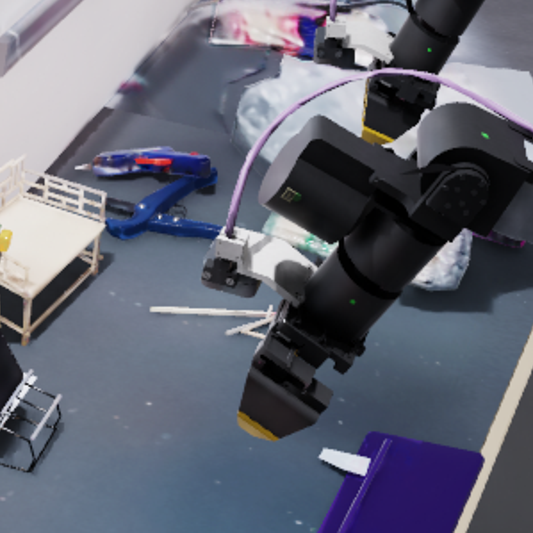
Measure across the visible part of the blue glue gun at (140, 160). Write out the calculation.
Physical size ≈ 14.8 cm
Edges: (93, 160), (210, 162)
Size in pixels = √((210 − 93)² + (162 − 160)²) = 117 px
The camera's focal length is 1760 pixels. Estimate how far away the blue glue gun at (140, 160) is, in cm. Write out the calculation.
Depth = focal length × physical size ÷ size in pixels = 1760 × 14.8 ÷ 117 = 222.6 cm
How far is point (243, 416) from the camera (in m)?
1.25
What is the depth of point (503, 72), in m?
2.48
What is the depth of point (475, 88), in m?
2.42
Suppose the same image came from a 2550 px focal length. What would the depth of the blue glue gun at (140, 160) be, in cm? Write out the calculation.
Depth = focal length × physical size ÷ size in pixels = 2550 × 14.8 ÷ 117 = 322.6 cm
